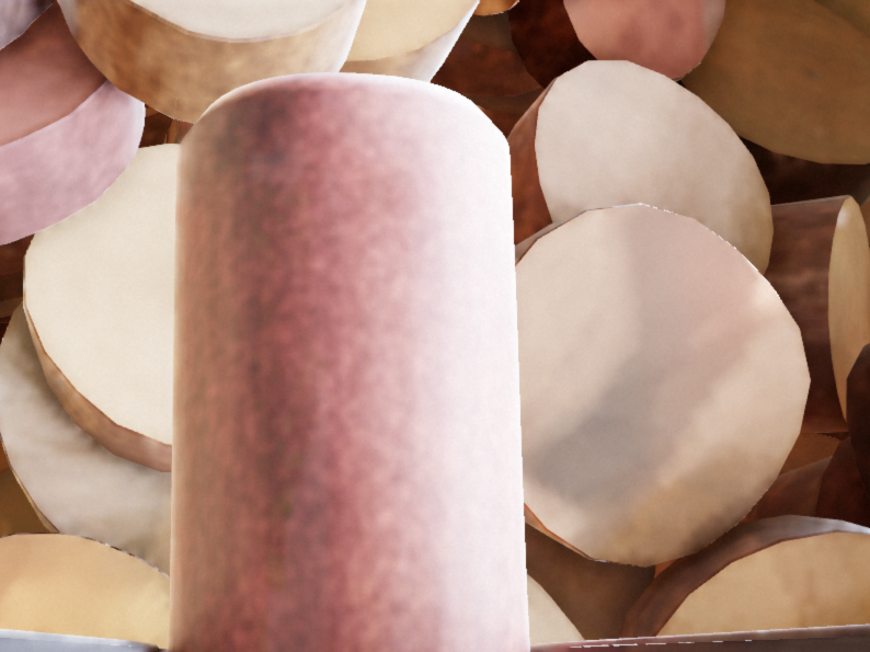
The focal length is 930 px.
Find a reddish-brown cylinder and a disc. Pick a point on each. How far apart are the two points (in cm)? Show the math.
Reddish-brown cylinder: pixel (332, 182), depth ≈ 7.6 cm
Disc: pixel (655, 423), depth ≈ 16.2 cm
Offset in the image plane ≈ 6.3 cm
Depth offset = 16.2 − 7.6 = 8.6 cm
Distance = √(offset in the image plane² + depth offset²) = √(6.3² + 8.6²) = 10.7 cm
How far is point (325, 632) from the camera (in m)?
0.07
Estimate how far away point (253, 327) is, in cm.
7.5
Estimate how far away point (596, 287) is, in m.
0.16
